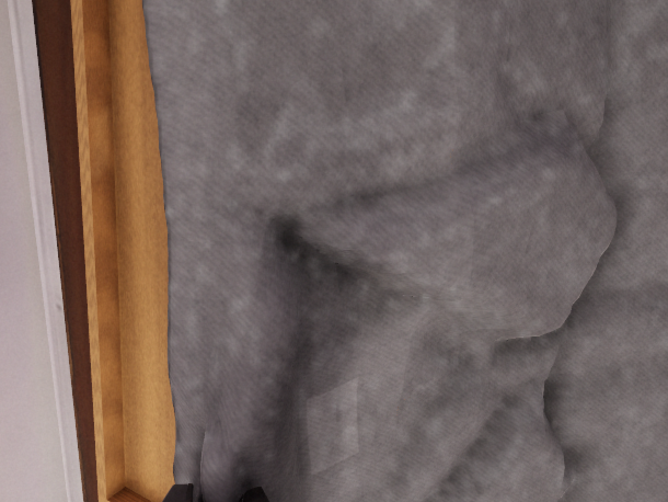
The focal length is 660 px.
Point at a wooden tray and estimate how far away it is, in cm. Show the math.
Location: (107, 320)
Opposite edges: (84, 248), (117, 247)
Size in pixels = √((117 - 84)² + (248 - 247)²) = 33 px
Physical size ≈ 1.9 cm
Distance from the camera = focal length · physical size / size in pixels = 660 · 1.9 / 33 = 38.0 cm
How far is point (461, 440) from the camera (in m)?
0.193
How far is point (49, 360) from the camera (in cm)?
49.3
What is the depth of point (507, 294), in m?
0.157
